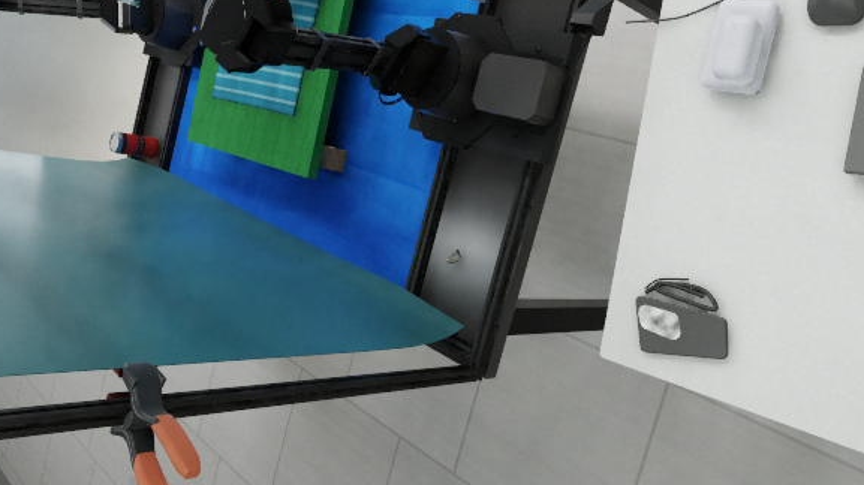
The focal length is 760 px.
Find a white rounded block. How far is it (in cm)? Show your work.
Position in the image: (752, 35)
Edge pixels: (729, 91), (751, 0)
Size in the image = sqrt((751 - 729)^2 + (91 - 0)^2) = 94 px
Real size ≈ 11.1 cm
Distance from the camera = focal length * real size / size in the image = 760 * 11.1 / 94 = 89.7 cm
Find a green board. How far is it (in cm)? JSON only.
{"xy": [214, 130], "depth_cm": 155.9}
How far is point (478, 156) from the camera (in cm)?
121.2
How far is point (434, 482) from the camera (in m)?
2.16
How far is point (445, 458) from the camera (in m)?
2.15
